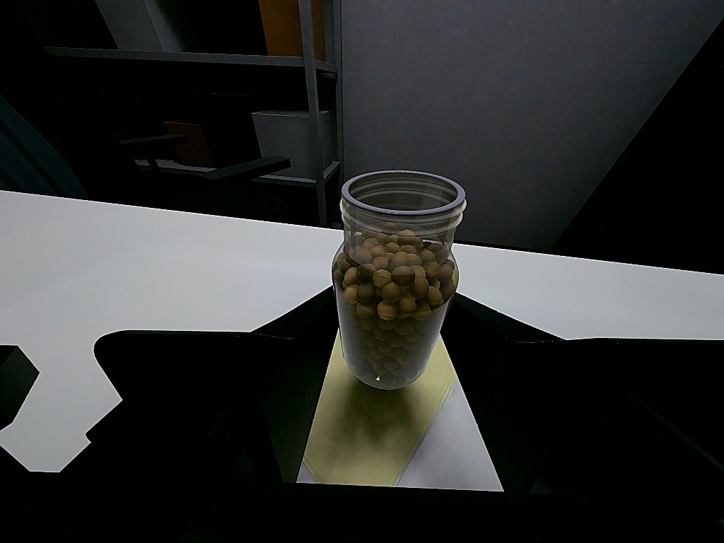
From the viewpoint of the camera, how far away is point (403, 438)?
0.12m

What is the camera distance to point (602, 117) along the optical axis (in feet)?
3.30

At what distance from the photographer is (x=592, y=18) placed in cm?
83.5

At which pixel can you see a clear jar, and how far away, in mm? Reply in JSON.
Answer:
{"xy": [418, 225], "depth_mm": 51}

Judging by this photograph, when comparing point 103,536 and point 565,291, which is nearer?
point 103,536

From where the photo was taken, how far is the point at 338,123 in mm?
1170

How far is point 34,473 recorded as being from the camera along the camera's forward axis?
0.131 ft

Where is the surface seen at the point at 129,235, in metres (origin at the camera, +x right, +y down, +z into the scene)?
(-0.293, -0.046, 0.269)

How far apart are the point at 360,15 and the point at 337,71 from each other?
0.21m

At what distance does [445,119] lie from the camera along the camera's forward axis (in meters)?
1.11

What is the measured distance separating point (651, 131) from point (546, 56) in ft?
2.02

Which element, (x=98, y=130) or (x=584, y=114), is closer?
(x=98, y=130)

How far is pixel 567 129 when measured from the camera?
1053 mm

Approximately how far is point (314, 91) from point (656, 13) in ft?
4.31

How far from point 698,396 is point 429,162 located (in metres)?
1.42

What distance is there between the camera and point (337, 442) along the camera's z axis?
12.0 centimetres

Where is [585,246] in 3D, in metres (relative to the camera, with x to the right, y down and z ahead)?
(1.438, -0.161, 1.377)

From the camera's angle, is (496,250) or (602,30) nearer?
(496,250)
